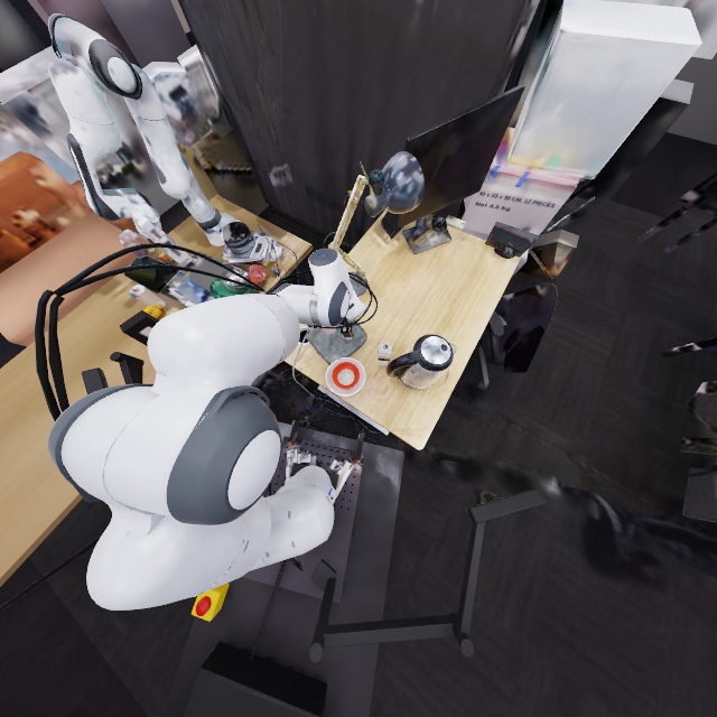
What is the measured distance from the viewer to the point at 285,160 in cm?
168.9

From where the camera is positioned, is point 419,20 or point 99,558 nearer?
point 99,558

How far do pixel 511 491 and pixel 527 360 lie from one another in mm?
922

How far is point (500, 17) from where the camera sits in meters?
0.719

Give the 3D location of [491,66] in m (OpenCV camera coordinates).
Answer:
(0.509, -1.120, 0.807)

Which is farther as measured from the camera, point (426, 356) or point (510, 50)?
point (510, 50)

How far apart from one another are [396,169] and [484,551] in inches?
75.80

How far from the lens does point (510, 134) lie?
3.524 feet

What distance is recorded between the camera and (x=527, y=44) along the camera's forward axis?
1.012m

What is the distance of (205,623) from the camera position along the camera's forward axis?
2.257 ft

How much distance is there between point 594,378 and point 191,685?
2.624 meters

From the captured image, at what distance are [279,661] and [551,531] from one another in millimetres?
1562

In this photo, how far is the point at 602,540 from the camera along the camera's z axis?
1.264 m

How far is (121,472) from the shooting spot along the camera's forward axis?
164 millimetres

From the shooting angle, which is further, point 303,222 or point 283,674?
point 303,222

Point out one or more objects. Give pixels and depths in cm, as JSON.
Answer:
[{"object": "black computer monitor", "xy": [477, 129], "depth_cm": 74.3}, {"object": "large white box", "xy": [615, 42], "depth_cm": 65.8}, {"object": "desk lamp", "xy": [398, 183], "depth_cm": 59.7}]

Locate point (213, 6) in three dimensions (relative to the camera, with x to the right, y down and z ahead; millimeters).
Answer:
(-780, -1895, 1132)

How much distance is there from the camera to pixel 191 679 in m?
0.646
